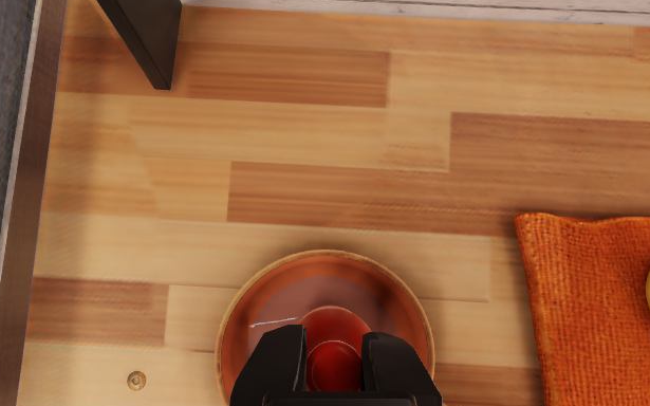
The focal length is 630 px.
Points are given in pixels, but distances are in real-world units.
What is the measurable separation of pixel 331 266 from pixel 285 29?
4.70 inches

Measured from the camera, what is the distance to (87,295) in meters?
0.289

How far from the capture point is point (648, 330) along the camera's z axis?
275 mm

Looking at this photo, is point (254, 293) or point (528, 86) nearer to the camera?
point (254, 293)

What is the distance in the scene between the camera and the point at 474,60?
0.306 metres

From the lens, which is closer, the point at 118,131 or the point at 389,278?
the point at 389,278

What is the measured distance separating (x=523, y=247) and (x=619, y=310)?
0.049m

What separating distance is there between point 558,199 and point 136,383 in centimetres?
21.2

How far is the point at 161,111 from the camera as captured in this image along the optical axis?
11.92 inches

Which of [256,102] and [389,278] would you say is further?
[256,102]

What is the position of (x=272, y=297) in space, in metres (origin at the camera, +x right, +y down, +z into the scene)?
(-0.024, 0.043, 0.286)

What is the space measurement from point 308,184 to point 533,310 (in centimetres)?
11.7

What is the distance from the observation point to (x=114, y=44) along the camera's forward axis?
30.8cm

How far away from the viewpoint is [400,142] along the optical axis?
0.984 feet

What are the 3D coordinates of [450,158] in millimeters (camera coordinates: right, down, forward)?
(60, -21, 298)

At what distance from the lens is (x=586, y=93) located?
11.94 inches

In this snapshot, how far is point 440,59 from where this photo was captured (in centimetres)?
30.6

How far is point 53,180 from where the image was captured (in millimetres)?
298

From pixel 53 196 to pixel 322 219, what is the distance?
12.8cm

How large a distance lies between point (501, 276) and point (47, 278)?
21.0 centimetres

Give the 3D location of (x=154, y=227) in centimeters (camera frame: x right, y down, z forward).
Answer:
(-8.0, 1.2, 29.4)
